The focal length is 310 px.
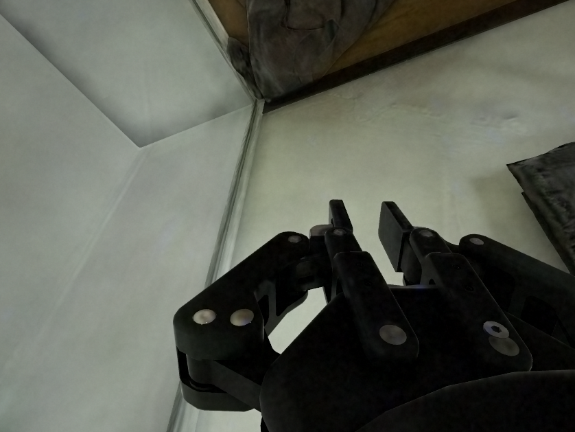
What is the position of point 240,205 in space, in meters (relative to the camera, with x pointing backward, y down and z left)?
(-1.002, -0.037, 0.144)

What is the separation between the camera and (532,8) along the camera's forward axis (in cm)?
93.1

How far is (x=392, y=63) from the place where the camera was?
1100mm

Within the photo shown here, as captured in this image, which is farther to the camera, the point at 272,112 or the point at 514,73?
the point at 272,112

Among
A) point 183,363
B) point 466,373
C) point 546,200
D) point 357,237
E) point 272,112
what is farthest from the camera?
point 272,112

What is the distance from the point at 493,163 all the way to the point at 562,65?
0.379 metres

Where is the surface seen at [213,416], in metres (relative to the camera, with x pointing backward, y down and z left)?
(-0.640, 0.383, 0.139)

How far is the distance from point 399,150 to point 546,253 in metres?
0.426

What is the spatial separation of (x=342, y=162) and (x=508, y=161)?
417 mm

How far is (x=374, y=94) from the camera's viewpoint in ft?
3.427

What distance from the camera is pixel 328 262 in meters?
0.124

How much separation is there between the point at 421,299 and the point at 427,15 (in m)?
1.317

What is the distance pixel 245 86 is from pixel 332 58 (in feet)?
1.248

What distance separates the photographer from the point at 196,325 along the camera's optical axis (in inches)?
3.21

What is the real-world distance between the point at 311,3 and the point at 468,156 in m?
0.719

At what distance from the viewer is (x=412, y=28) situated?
1100mm

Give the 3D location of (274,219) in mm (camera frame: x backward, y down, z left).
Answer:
(-894, 7, 34)

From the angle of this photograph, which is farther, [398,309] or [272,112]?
[272,112]

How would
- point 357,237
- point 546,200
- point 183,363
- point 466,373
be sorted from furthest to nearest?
point 357,237 → point 546,200 → point 183,363 → point 466,373

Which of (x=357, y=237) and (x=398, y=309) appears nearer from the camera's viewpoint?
(x=398, y=309)

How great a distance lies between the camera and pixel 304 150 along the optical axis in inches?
40.47

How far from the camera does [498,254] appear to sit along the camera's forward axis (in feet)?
0.360

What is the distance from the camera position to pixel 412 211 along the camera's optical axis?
0.699 meters
